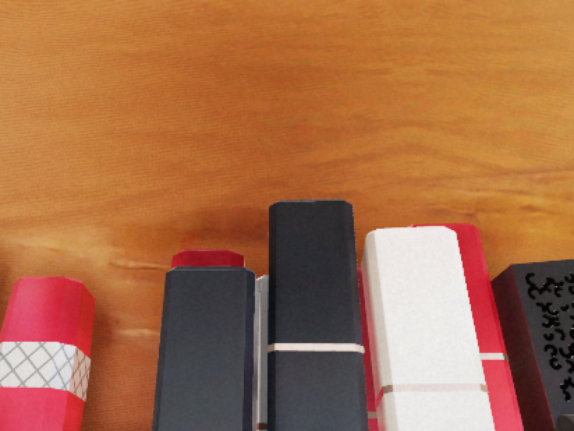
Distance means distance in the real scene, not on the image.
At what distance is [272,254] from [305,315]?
0.017 meters

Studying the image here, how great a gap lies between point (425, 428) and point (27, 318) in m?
0.100

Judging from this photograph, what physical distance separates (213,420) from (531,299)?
0.081m

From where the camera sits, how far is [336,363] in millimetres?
124

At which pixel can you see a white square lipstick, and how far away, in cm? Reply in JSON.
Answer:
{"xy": [424, 361], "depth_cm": 12.4}

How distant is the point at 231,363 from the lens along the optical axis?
12.0 centimetres

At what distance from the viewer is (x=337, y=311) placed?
5.08 inches

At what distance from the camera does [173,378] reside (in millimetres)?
119

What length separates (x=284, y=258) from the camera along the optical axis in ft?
0.444

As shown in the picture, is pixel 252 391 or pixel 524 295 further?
pixel 524 295

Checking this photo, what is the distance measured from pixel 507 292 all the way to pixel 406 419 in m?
0.050

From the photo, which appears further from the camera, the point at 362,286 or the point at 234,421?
the point at 362,286

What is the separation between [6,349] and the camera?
0.467ft

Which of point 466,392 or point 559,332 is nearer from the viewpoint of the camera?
point 466,392

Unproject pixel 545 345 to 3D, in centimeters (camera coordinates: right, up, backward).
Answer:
(5.9, -3.0, -14.1)

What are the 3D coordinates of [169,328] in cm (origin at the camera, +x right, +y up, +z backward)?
(-2.5, -2.4, -12.3)

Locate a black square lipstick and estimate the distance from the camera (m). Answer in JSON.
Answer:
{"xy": [328, 371], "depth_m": 0.123}

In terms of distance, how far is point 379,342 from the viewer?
0.128 m

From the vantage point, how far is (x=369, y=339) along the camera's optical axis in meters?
0.143
